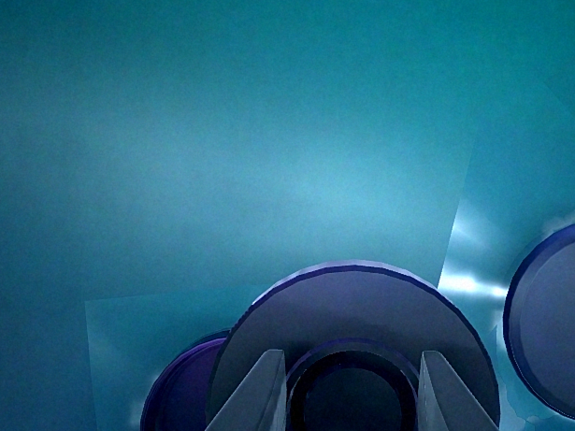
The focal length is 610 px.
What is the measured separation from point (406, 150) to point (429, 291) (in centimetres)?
8.8

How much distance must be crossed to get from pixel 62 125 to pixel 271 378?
0.138m

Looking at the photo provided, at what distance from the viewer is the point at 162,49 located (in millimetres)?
197

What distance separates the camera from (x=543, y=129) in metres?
0.185

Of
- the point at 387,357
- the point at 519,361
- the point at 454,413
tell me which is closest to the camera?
the point at 454,413

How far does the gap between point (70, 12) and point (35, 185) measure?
2.22 inches

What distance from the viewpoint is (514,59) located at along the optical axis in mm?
185

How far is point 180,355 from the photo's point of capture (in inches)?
7.45

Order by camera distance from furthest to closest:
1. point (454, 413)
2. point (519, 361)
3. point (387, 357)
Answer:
point (519, 361) → point (387, 357) → point (454, 413)

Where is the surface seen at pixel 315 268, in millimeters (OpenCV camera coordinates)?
(5, 10, 115)

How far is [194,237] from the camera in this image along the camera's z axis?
0.199 metres

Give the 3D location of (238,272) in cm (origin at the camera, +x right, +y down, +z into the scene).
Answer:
(-1.5, 1.8, 19.8)

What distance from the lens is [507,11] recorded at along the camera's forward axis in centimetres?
18.4

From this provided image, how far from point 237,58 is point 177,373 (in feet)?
0.334

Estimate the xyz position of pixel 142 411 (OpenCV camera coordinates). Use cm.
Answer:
(-4.3, 6.0, 19.2)

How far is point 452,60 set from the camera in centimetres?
18.7

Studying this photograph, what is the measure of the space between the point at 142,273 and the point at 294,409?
0.329ft

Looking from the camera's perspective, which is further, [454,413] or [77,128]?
[77,128]

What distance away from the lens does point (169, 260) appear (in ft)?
0.658

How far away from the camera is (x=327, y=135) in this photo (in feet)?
0.632

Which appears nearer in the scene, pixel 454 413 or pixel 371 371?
pixel 454 413

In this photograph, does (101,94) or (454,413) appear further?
(101,94)
